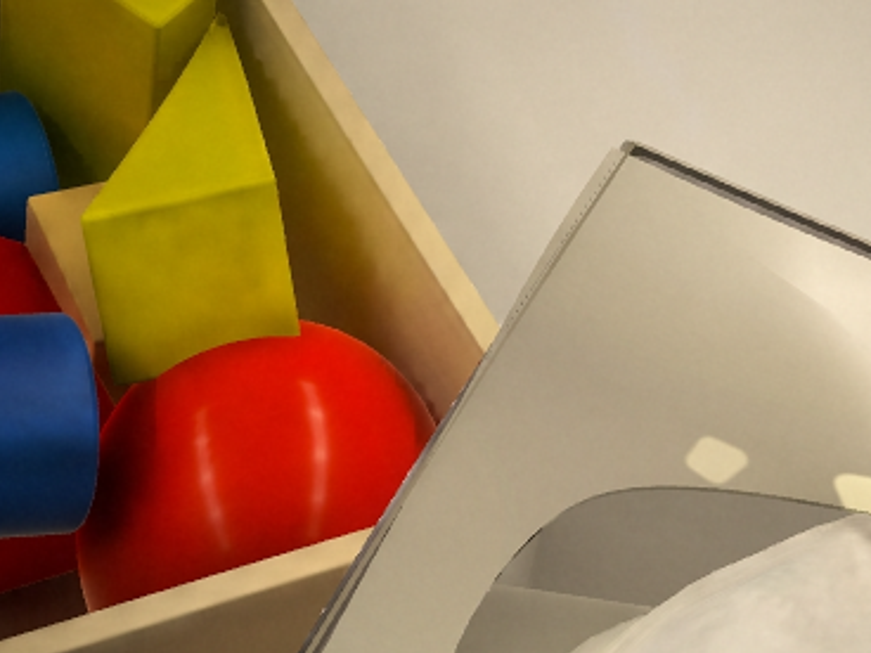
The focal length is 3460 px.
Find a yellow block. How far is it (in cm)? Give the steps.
Position in the image: (209, 176)
Opposite edges: (80, 218), (274, 179)
Size in the image = √((274 - 80)² + (218 - 179)²) = 198 px
Actual size ≈ 2.5 cm
Distance from the camera = focal length · actual size / size in the image = 3460 · 2.5 / 198 = 43.7 cm
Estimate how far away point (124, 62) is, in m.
0.491
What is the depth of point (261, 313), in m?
0.456
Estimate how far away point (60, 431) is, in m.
0.434
